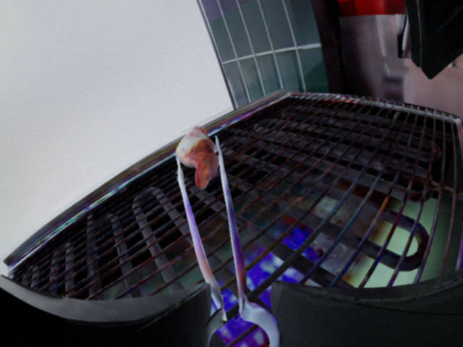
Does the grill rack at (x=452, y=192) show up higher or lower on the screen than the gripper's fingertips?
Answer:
higher
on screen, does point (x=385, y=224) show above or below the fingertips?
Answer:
above
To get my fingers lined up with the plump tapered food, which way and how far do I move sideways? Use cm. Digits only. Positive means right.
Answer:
-4.4
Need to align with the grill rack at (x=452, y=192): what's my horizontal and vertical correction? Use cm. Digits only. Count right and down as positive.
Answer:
(19.6, -1.8)
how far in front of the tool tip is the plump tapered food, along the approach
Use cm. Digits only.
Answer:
17.3
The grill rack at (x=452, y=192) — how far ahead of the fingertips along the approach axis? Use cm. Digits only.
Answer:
3.4
